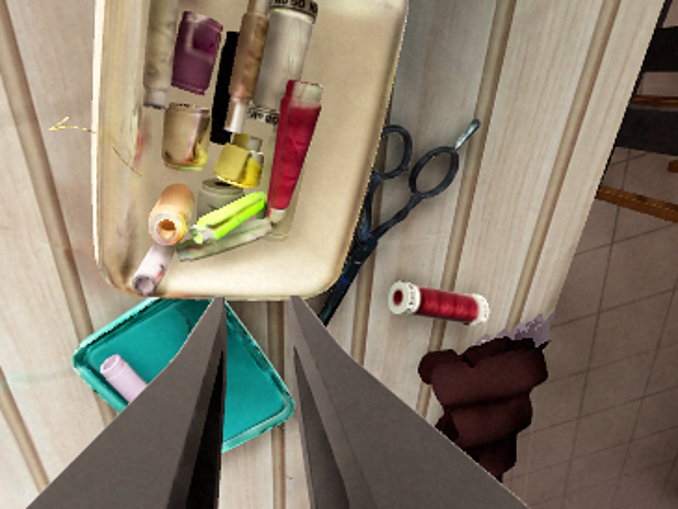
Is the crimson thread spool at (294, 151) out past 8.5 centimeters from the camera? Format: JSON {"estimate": true}
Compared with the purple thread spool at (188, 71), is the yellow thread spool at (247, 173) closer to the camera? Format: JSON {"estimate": false}
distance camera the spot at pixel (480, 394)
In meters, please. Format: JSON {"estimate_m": 0.284}
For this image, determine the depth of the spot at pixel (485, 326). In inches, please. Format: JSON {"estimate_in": 11.5}
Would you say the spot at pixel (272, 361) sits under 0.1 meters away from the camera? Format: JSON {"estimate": false}
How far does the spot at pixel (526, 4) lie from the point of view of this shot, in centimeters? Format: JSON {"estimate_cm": 19.6}
